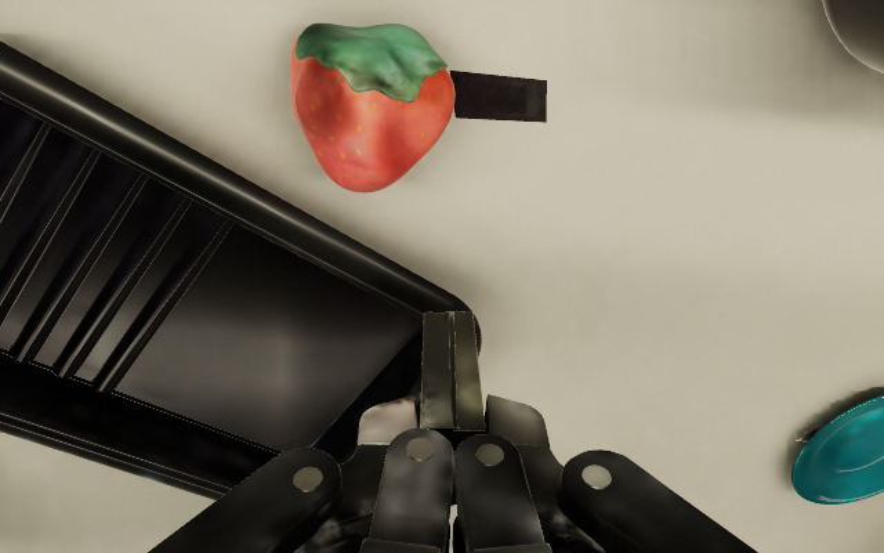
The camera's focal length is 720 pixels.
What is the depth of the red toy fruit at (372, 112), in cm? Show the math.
True size ≈ 5.4 cm
Endpoints: (372, 24), (372, 192)
Apparent size = 192 − 24 = 168 px
Depth = focal length × true size ÷ apparent size = 720 × 5.4 ÷ 168 = 23.1 cm
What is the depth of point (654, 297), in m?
0.341
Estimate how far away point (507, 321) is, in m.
0.335
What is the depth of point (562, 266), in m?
0.321
